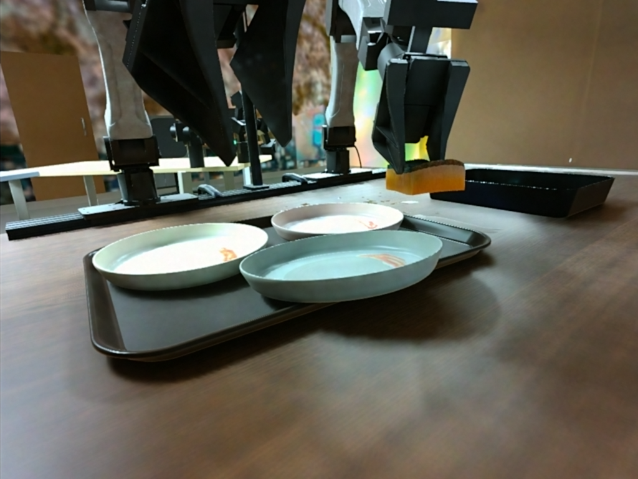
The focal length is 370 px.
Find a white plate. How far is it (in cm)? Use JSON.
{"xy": [188, 251], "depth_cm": 46.0}
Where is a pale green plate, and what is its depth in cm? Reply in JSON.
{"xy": [313, 267], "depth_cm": 37.7}
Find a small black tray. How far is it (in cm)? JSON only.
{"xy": [496, 195], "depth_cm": 62.3}
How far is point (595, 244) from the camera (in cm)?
44.0
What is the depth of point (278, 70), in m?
0.254
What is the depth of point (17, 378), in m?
0.238
